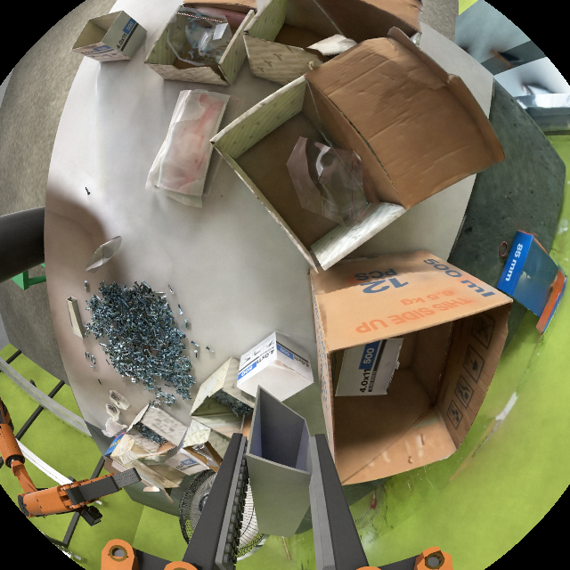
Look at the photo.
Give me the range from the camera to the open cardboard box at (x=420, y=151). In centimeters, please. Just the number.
20.6

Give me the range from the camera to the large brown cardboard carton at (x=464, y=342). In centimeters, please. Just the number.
25.9

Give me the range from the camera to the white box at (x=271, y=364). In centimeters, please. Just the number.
35.7

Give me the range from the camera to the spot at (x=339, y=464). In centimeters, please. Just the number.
30.1

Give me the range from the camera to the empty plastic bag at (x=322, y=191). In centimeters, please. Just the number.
29.4

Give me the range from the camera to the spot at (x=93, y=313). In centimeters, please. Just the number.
41.2

